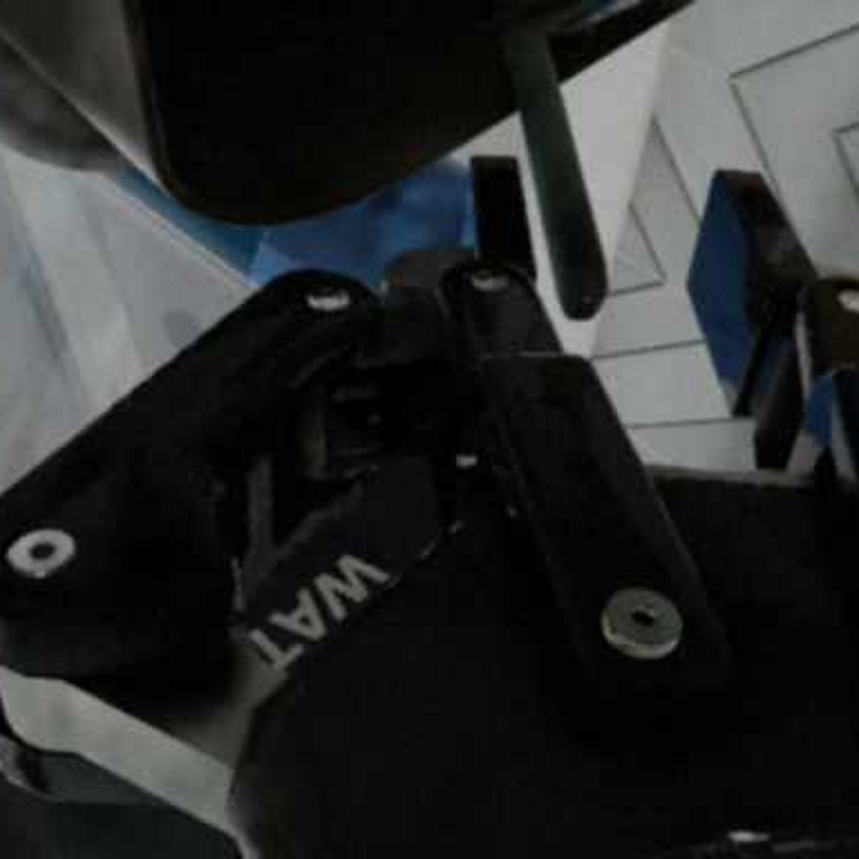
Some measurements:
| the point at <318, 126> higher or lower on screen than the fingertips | higher |
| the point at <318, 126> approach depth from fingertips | 3.5 centimetres |
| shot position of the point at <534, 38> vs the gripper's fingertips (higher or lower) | higher |
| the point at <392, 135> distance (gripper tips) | 4.9 centimetres |
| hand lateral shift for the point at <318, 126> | 4.8 centimetres to the left |
